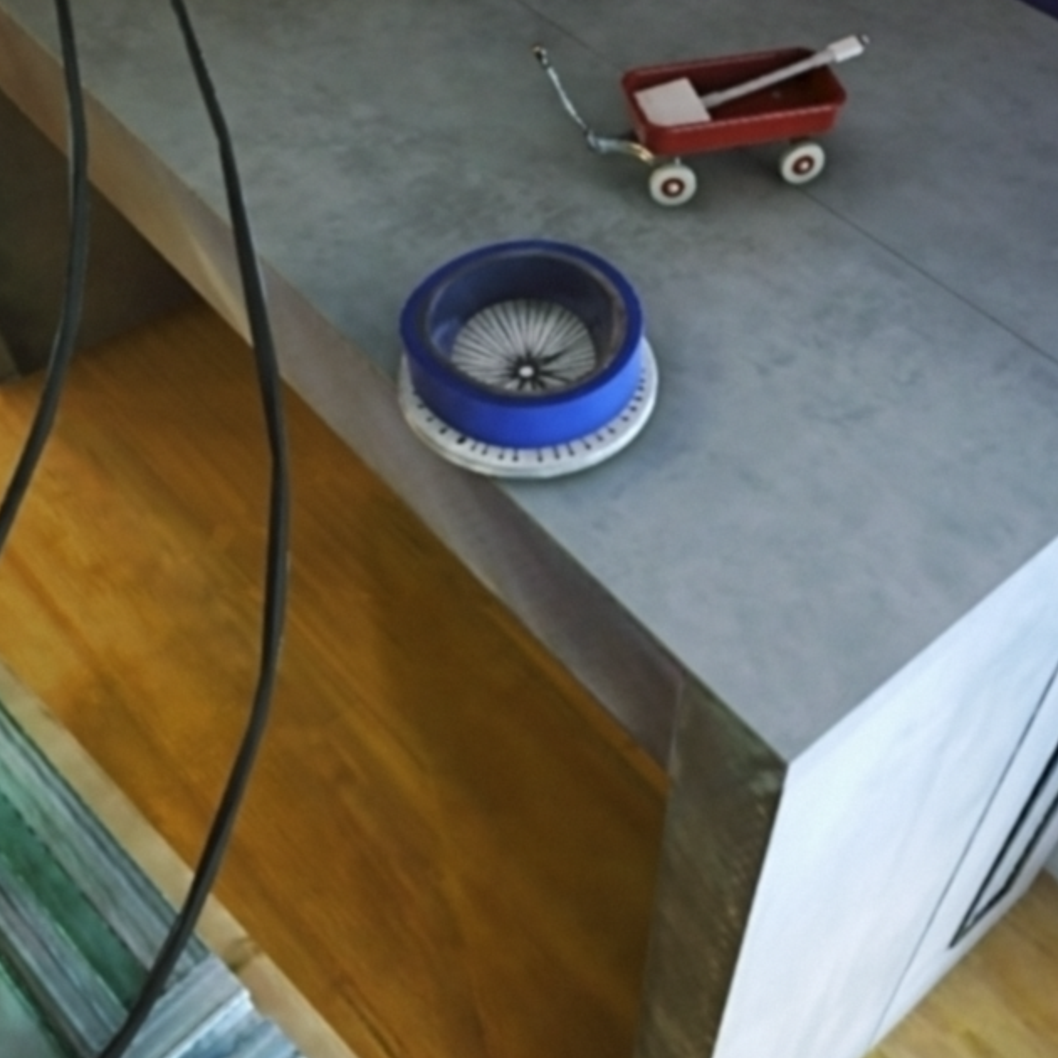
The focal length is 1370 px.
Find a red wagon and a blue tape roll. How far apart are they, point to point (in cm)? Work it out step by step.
Red wagon: pixel (731, 123), depth ≈ 61.6 cm
Blue tape roll: pixel (502, 269), depth ≈ 56.9 cm
Difference across the image ≈ 12.2 cm
Depth difference = 61.6 − 56.9 = 4.7 cm
Distance = √(difference across the image² + depth difference²) = √(12.2² + 4.7²) = 13.1 cm
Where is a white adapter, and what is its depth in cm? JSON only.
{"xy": [670, 99], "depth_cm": 63.5}
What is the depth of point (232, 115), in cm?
67.8
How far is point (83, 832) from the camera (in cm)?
36.7
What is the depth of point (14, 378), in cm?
157.8
